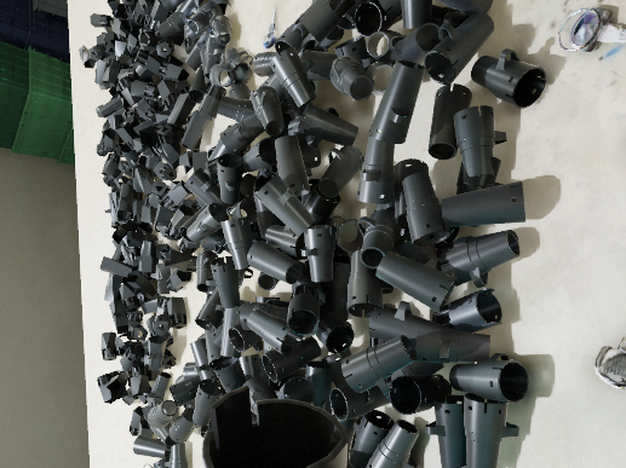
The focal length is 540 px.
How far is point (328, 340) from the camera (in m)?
0.438
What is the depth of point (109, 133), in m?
0.907
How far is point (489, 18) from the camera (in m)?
0.365
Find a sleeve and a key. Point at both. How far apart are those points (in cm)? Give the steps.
Sleeve: pixel (486, 374), depth ≈ 32.5 cm
Key: pixel (595, 22), depth ≈ 31.2 cm
Gap across the image ≈ 21.2 cm
Depth gap = 32.5 - 31.2 = 1.3 cm
Straight-line distance = sqrt(gap across the image^2 + depth gap^2) = sqrt(21.2^2 + 1.3^2) = 21.2 cm
